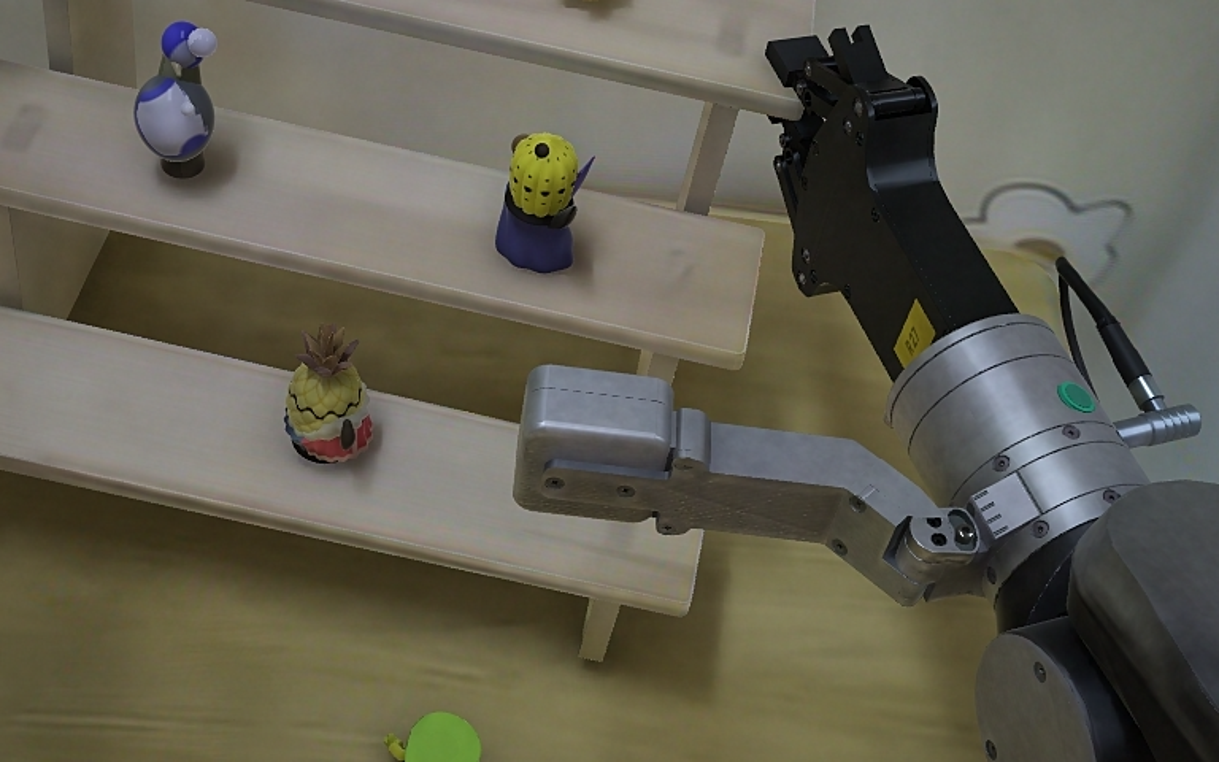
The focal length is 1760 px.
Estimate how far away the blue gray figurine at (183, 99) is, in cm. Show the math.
Real size ≈ 2.5 cm
Endpoints: (135, 98), (210, 100)
Apparent size = √((210 − 135)² + (100 − 98)²) = 75 px
Depth = focal length × real size / apparent size = 1760 × 2.5 / 75 = 58.7 cm
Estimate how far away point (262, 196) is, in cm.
62.3
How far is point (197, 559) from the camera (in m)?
0.669
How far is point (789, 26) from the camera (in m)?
0.632
